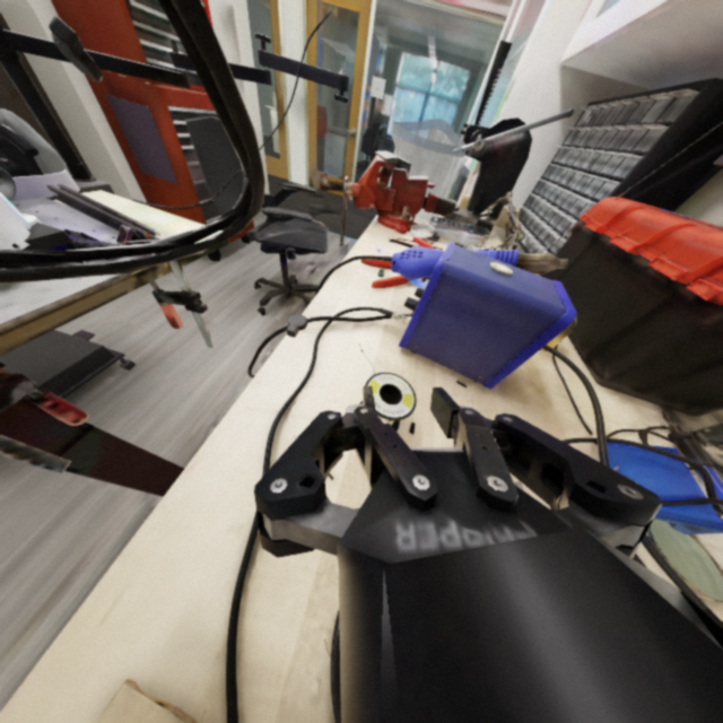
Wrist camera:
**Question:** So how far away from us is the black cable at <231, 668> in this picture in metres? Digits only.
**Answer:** 0.124

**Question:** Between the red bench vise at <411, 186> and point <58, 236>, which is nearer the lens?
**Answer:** point <58, 236>

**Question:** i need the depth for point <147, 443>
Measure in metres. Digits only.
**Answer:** 0.974

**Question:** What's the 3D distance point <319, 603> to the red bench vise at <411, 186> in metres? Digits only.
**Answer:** 0.876

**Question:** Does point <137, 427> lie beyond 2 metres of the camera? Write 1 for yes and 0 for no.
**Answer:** 0

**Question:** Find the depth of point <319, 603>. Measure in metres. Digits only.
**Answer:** 0.150

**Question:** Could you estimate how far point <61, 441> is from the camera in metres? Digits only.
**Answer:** 0.384

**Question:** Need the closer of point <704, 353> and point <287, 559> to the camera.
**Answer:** point <287, 559>

